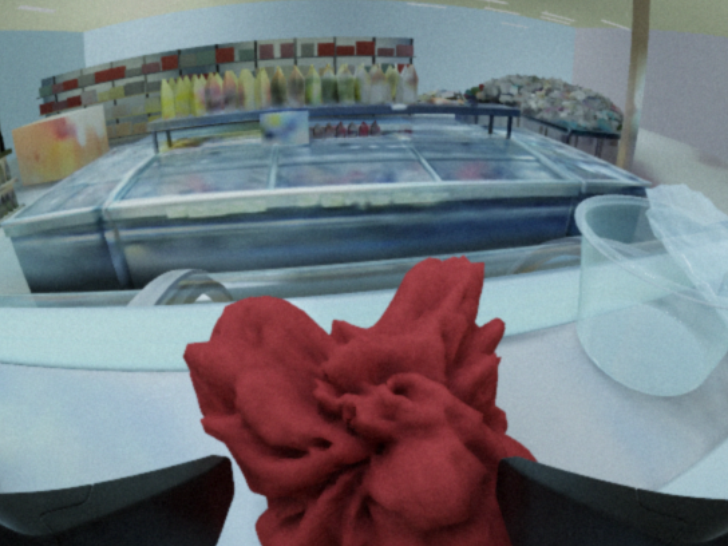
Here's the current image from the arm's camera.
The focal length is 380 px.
Measured in the wrist cam image, the clear plastic tub at (655,287)'s vertical distance from the end effector's aim line is 0.039 m up.
The lateral shift required before the jaws line up with the clear plastic tub at (655,287) is 0.135 m to the right.
The alignment correction needed for the red cloth at (384,420) in the gripper's frame is 0.005 m to the right and 0.012 m up.
Projected onto the approach axis, the distance from the fingertips to the clear plastic tub at (655,287) comes to 0.070 m.
Getting the TCP in line with the spot at (280,324) takes 0.024 m to the left and 0.034 m up.
The lateral and vertical move bringing the gripper in line with the spot at (556,347) is 0.118 m to the right and 0.001 m up.
The horizontal offset in the image from the tool tip to the spot at (24,331) is 0.266 m to the left.
The approach depth from the fingertips to the red cloth at (384,420) is about 0.011 m.
